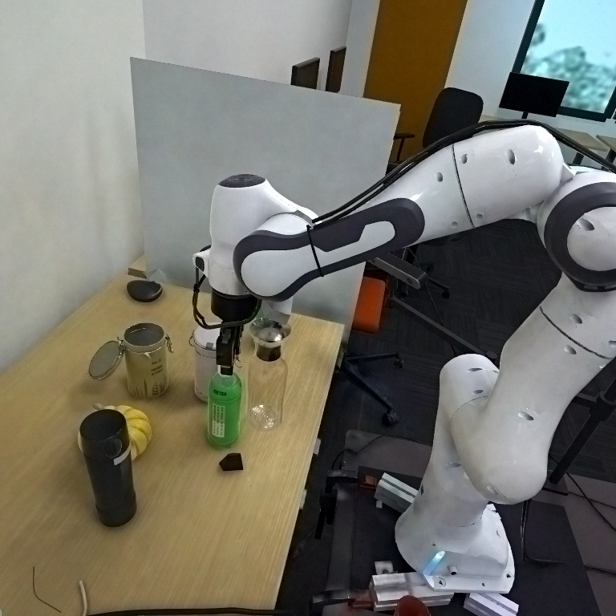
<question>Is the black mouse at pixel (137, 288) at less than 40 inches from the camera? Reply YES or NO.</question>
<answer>NO.</answer>
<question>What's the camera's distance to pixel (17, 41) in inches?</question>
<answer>It's 37.3 inches away.</answer>
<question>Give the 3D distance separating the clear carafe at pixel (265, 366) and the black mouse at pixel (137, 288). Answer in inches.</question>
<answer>About 24.6 inches.</answer>
